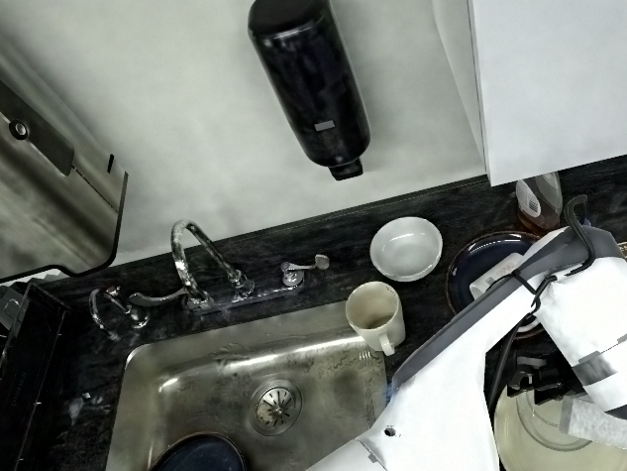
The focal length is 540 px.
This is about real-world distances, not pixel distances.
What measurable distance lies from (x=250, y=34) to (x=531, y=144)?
366 mm

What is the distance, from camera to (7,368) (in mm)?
1018

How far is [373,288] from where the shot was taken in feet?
3.043

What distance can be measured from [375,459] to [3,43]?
705mm

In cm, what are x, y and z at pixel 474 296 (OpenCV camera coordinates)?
(28.6, 10.8, 91.9)

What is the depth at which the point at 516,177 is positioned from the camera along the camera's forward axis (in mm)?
512

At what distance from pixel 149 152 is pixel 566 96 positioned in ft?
2.231

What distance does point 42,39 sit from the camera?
751mm

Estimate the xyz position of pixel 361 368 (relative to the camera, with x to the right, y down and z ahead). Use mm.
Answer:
(101, 271, 1102)

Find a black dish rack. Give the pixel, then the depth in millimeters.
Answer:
[18, 439], 1009 millimeters

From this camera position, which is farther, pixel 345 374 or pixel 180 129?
pixel 345 374

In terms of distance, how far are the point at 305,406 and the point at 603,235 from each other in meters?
0.786

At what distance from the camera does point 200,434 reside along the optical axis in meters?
1.117

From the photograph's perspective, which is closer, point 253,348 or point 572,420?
point 572,420

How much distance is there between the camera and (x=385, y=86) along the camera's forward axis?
0.820 m

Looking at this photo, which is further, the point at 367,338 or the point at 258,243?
the point at 258,243

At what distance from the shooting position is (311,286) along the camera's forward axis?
42.89 inches

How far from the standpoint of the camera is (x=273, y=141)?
2.961 feet

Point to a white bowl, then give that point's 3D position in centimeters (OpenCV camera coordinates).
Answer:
(402, 236), at (18.2, 0.1, 106.5)
